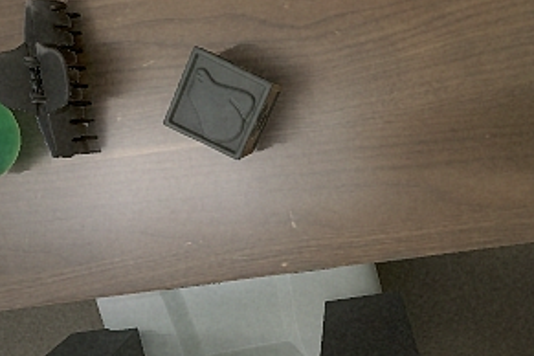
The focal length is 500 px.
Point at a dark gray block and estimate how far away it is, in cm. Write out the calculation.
Location: (248, 100)
Endpoints: (178, 83), (265, 126)
Span in pixels = sqrt((265 - 178)^2 + (126 - 83)^2) = 97 px
True span ≈ 6.5 cm
Depth = focal length * true span / span in pixels = 500 * 6.5 / 97 = 33.5 cm
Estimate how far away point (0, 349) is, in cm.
135.9
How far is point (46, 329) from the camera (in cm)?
134.3
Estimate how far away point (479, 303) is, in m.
1.300
